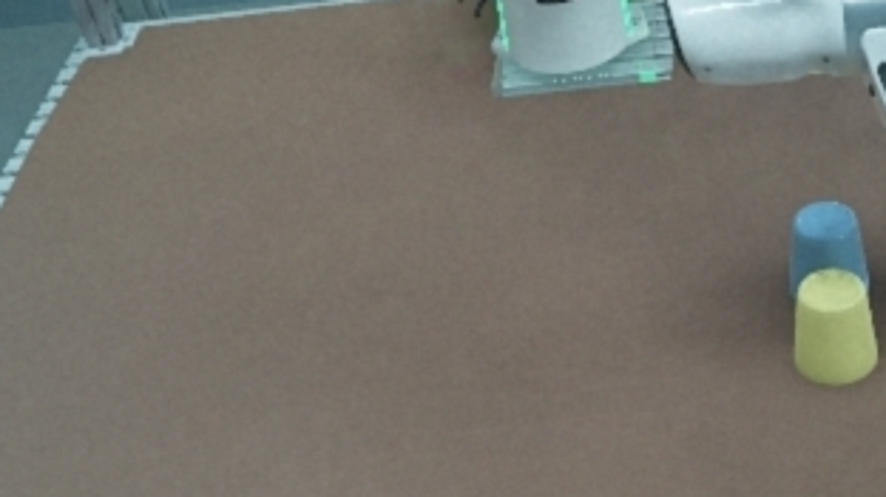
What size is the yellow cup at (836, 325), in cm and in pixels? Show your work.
Actual size ≈ 10.2 cm
Edges: (836, 269), (836, 386)
Size in the image = 386 - 269 = 117 px
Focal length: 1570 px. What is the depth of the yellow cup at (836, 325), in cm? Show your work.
Depth = focal length × actual size / size in the image = 1570 × 10.2 / 117 = 136.9 cm
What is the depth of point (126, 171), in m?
1.827
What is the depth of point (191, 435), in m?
1.455
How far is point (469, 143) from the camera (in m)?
1.763
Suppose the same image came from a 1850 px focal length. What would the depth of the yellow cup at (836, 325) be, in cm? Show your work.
Depth = focal length × actual size / size in the image = 1850 × 10.2 / 117 = 161.3 cm
